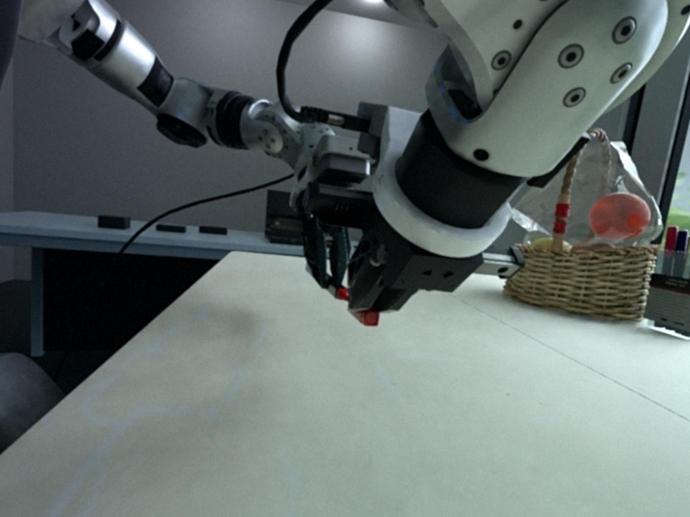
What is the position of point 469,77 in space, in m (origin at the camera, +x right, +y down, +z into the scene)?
(0.039, -0.057, 0.117)

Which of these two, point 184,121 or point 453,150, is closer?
point 453,150

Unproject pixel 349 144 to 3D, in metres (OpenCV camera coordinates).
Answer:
(0.003, -0.096, 0.311)

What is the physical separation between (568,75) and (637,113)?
2036mm

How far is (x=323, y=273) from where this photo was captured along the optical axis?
1.054ft

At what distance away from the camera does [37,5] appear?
1.006ft

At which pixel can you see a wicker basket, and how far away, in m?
(592, 294), 0.565 m

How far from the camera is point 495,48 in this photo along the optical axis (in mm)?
100

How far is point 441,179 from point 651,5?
0.068 meters

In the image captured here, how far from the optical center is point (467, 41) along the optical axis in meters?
0.098

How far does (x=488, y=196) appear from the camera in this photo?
13.7cm

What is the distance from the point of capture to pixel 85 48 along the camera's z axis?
353 mm

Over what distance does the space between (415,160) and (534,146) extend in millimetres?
42

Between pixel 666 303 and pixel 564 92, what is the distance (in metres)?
0.583

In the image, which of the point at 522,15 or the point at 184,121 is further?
the point at 184,121

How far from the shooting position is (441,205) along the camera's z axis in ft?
0.469

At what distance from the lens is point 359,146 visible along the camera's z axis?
225 millimetres

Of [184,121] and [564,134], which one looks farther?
[184,121]
